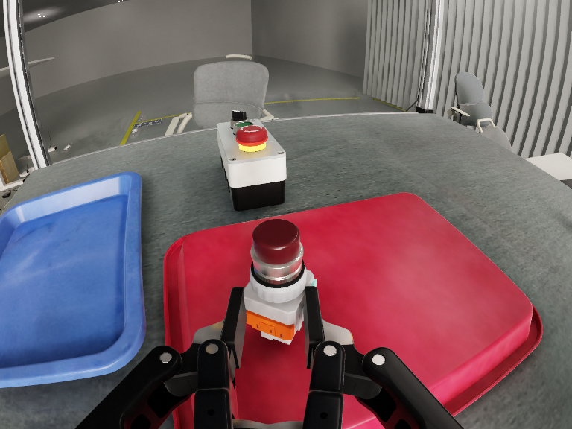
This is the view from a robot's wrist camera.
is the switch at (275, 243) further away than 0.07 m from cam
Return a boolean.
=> True
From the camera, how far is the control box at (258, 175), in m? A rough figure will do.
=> 0.33
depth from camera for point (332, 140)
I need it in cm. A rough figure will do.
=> 55
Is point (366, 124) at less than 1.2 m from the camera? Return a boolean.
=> True
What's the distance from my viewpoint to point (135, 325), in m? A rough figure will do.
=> 0.18
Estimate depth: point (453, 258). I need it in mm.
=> 234
